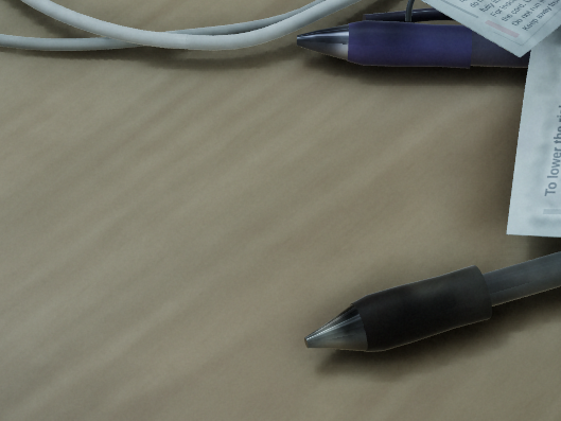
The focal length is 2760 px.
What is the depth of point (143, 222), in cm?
67.3
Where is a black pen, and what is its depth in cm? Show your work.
Position in the image: (452, 296)
Edges: (427, 278), (442, 331)
Size in the image = √((442 − 427)² + (331 − 278)²) = 55 px
Real size ≈ 1.3 cm
Depth = focal length × real size / size in the image = 2760 × 1.3 / 55 = 65.2 cm
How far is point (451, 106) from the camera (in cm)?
69.5
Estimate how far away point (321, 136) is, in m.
0.69
